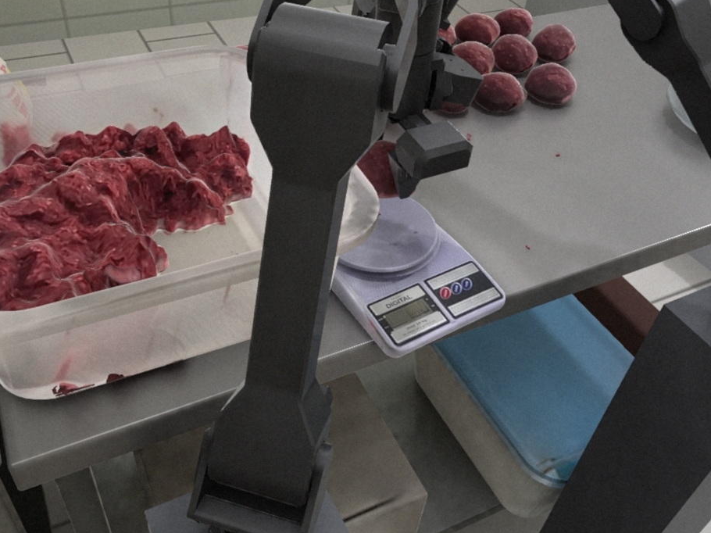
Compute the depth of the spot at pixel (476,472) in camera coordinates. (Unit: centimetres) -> 135.5 cm.
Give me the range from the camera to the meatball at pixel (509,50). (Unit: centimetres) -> It's roughly 113.6 cm from the lens.
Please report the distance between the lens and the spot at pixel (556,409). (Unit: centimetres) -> Maybe 120.1 cm.
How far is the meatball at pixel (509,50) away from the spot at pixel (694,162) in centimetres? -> They're about 33.2 cm apart.
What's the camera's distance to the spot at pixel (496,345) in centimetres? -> It's 129.6 cm away.
